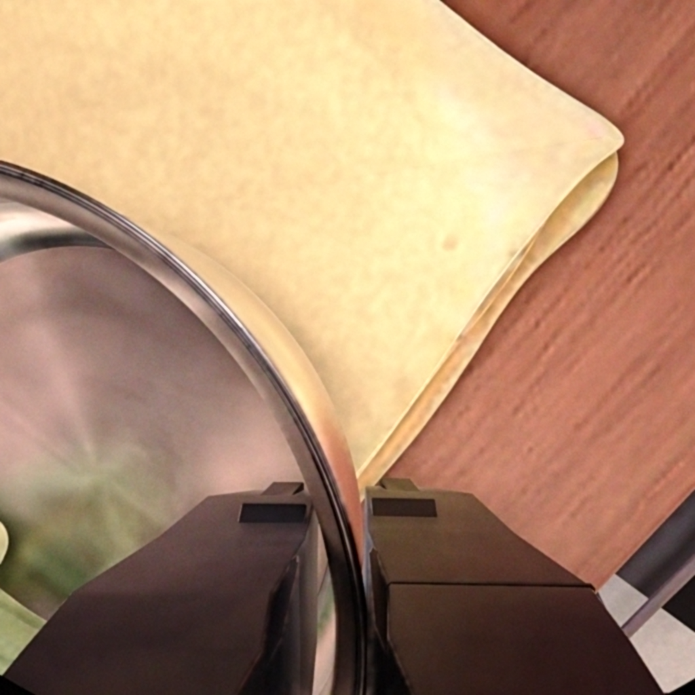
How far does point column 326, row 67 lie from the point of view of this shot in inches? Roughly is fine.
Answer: 4
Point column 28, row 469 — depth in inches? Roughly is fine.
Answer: 4
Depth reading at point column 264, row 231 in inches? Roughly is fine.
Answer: 5
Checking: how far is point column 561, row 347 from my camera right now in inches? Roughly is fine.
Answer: 5
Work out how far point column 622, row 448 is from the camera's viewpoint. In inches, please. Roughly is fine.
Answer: 5
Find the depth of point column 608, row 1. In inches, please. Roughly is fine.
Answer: 4
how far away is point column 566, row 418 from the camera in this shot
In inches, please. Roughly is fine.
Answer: 5
